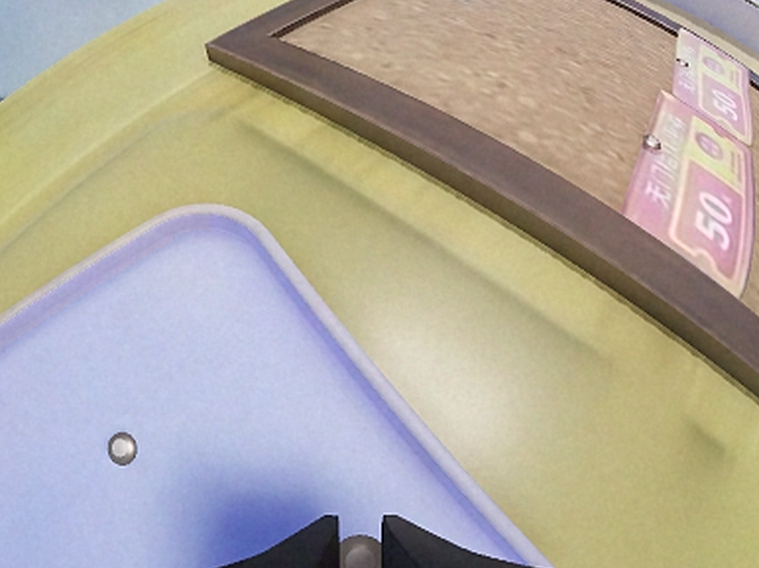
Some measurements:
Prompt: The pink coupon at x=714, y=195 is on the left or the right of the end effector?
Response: Right, as far as I can tell.

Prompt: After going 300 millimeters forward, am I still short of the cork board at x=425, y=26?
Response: No.

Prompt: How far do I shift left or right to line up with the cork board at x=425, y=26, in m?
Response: From here, 0.042 meters to the right.

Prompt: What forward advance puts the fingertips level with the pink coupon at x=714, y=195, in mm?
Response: Something like 79 millimeters.

